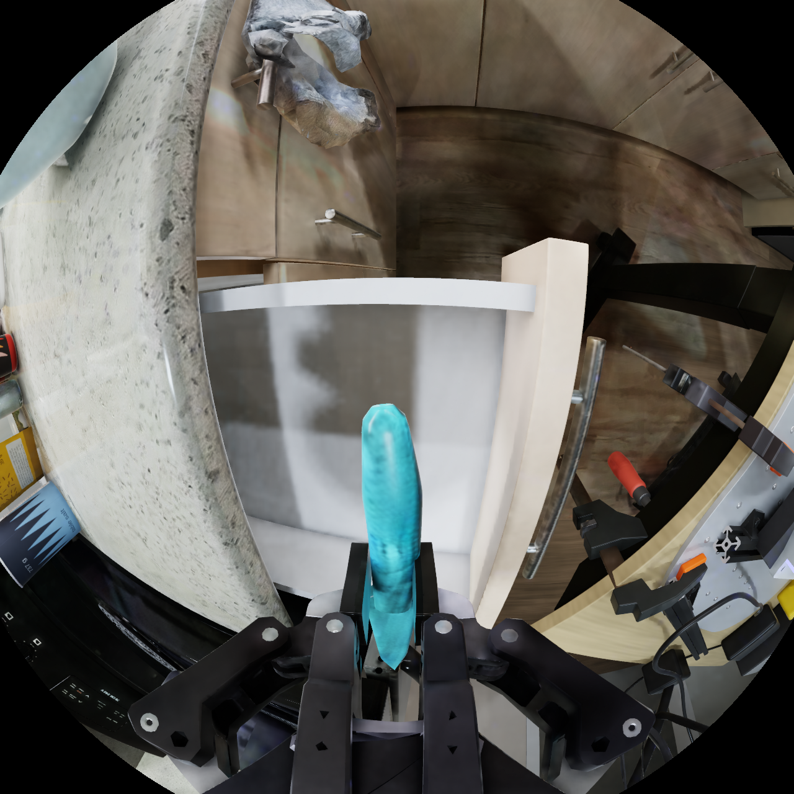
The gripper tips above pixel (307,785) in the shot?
Yes.

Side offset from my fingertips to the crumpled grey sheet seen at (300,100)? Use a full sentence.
Measured sideways from the fingers, the position of the crumpled grey sheet seen at (300,100) is 3.2 inches to the left.

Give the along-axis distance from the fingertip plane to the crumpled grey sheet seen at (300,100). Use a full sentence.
To be level with the crumpled grey sheet seen at (300,100), the gripper must still advance 5.4 inches.

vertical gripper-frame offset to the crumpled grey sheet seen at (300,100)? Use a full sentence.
In the tool frame, the up-or-down offset from the tool line to the crumpled grey sheet seen at (300,100) is 11.8 inches up.

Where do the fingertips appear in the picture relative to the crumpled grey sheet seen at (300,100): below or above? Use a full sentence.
In the picture, the fingertips are below the crumpled grey sheet seen at (300,100).

